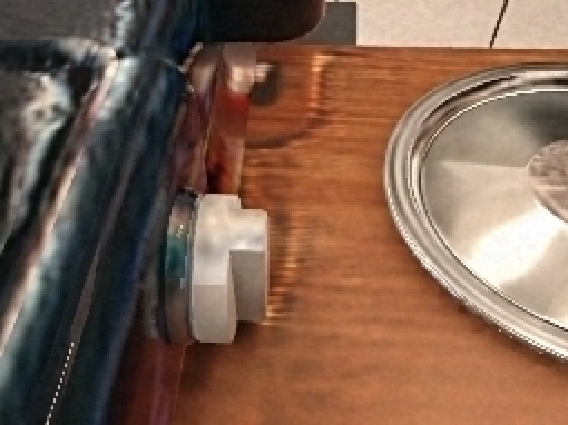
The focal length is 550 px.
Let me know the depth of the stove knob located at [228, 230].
92 mm.
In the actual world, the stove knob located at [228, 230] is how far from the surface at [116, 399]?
34 mm.
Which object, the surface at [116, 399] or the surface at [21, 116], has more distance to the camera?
The surface at [21, 116].
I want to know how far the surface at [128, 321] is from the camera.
72 mm.
